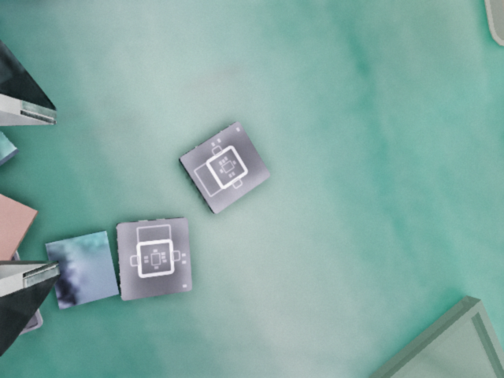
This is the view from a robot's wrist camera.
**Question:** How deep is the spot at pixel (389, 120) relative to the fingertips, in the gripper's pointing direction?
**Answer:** Something like 13.7 cm.

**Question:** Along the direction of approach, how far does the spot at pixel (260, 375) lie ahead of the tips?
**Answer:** Around 9.9 cm forward.

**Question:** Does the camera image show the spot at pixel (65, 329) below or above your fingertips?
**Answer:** The spot at pixel (65, 329) appears below the fingertips in the camera image.

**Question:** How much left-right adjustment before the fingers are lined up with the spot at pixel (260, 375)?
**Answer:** It comes to 8.0 cm to the right.

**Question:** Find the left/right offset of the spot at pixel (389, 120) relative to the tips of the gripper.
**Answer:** I'd say 16.1 cm to the right.

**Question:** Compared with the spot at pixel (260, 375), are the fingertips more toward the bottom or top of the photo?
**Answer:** The fingertips are nearer the top of the photo than the spot at pixel (260, 375).

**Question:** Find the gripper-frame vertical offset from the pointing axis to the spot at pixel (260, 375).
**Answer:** Go 10.6 cm down.

